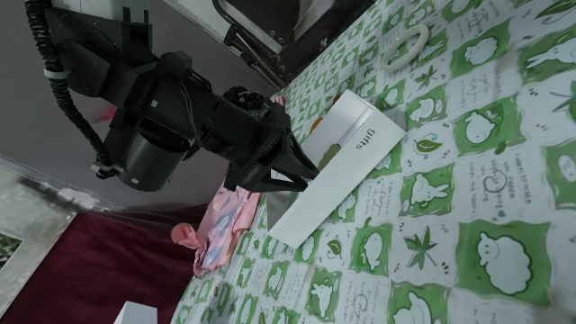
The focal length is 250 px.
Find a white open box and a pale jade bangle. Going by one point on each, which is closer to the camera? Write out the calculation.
White open box: at (355, 154), depth ≈ 26.7 cm
Pale jade bangle: at (416, 30), depth ≈ 33.8 cm
Depths: 26.7 < 33.8
Answer: white open box
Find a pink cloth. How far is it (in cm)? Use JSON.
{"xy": [210, 236], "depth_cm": 62.8}
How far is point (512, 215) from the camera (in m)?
0.151
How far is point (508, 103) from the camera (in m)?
0.189
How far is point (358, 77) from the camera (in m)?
0.433
